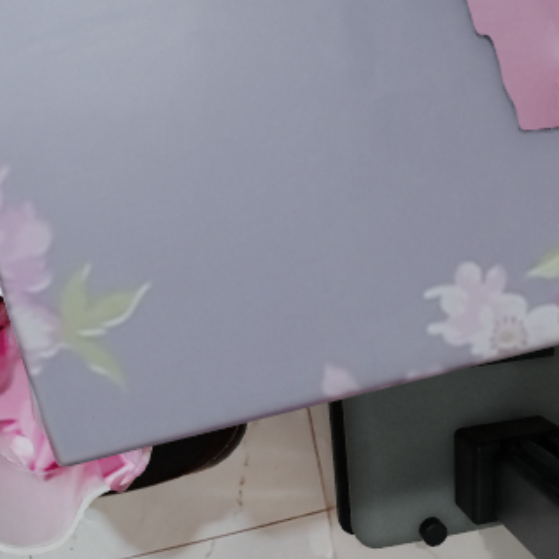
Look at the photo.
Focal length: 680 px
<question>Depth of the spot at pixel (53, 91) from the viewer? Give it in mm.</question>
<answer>155 millimetres</answer>
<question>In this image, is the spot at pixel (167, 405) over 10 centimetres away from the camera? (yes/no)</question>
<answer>yes</answer>
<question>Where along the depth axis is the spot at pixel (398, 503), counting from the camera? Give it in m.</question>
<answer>0.987 metres</answer>
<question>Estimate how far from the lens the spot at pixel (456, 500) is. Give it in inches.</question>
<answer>38.9 inches</answer>
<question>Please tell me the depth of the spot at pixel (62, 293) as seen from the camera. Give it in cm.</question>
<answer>15.9 centimetres</answer>
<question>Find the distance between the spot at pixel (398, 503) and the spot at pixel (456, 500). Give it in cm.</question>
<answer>9.3 centimetres</answer>
